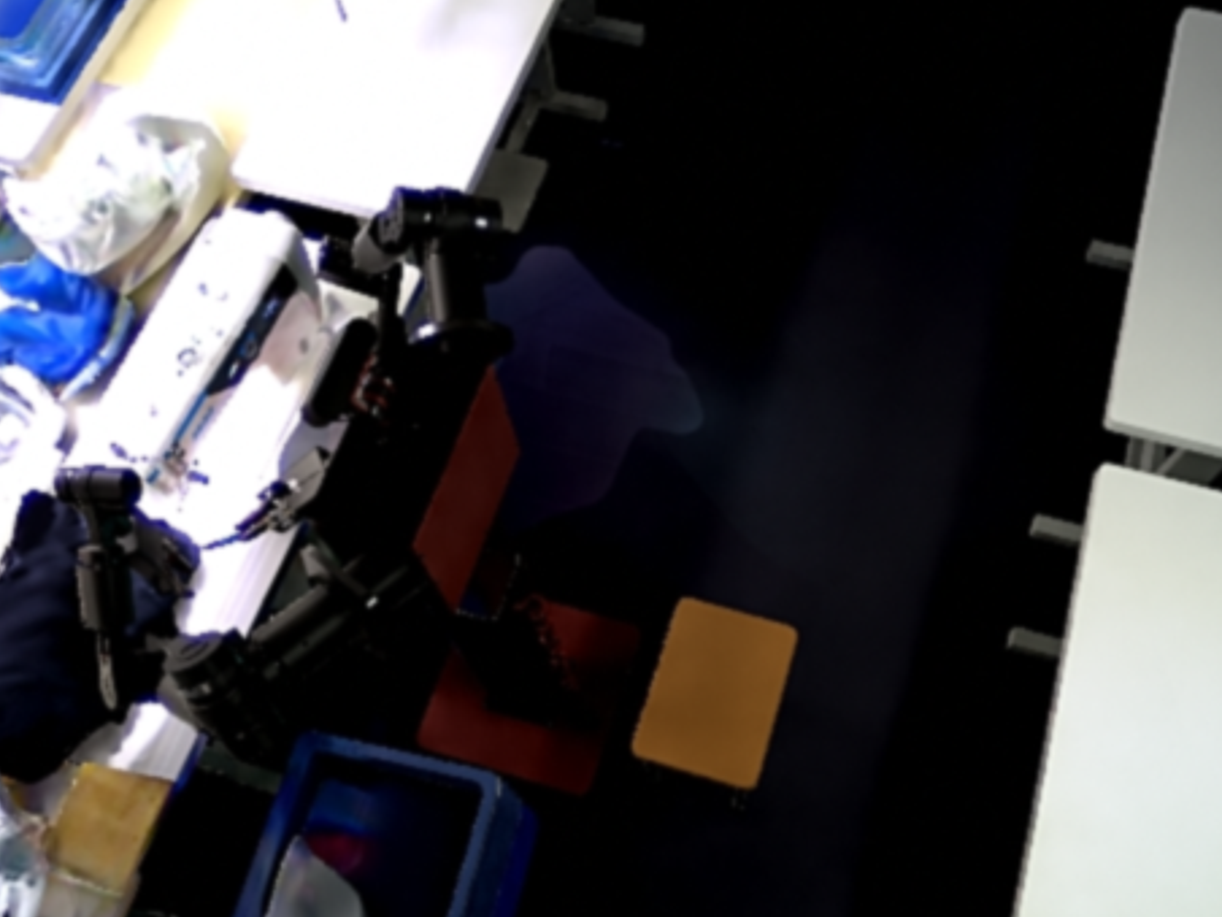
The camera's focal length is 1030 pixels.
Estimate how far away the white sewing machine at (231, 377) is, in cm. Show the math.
Actual size: about 28.2 cm
Opposite edges: (170, 346), (294, 410)
Size in the image = sqrt((294 - 170)^2 + (410 - 346)^2) = 140 px
Distance from the camera = focal length * actual size / size in the image = 1030 * 28.2 / 140 = 207.5 cm
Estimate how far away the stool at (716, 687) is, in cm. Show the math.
Actual size: about 37.9 cm
Opposite edges: (691, 773), (740, 611)
Size in the image = sqrt((740 - 691)^2 + (773 - 611)^2) = 169 px
Distance from the camera = focal length * actual size / size in the image = 1030 * 37.9 / 169 = 231.0 cm
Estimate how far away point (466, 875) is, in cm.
200.2
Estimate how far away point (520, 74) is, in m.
2.483
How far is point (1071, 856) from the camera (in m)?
1.818
